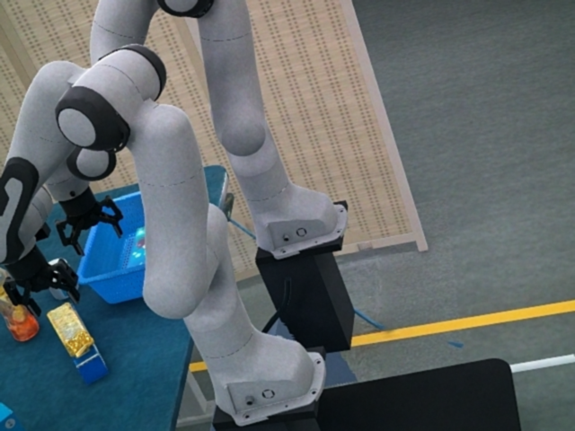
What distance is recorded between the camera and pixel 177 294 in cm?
159.3

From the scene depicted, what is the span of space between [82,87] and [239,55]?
0.568 metres

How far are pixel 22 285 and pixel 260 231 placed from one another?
554 mm

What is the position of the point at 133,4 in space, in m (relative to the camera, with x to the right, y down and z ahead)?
(-0.302, -0.412, 1.891)

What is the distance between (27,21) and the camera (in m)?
2.873

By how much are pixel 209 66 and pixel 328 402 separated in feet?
3.423

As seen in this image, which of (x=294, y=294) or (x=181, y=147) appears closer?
(x=181, y=147)

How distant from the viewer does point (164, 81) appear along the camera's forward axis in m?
1.591

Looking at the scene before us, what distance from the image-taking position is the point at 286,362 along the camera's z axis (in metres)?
1.793

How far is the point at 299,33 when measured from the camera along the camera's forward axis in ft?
9.531

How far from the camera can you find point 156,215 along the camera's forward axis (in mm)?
1585

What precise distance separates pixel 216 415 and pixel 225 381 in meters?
0.098

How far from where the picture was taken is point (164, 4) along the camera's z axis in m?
1.848

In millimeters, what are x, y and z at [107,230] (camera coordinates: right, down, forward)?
(-456, 38, 2447)

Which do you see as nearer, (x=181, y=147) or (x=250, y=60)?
(x=181, y=147)

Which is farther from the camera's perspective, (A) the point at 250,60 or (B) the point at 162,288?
(A) the point at 250,60

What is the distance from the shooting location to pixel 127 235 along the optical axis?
251.8 cm
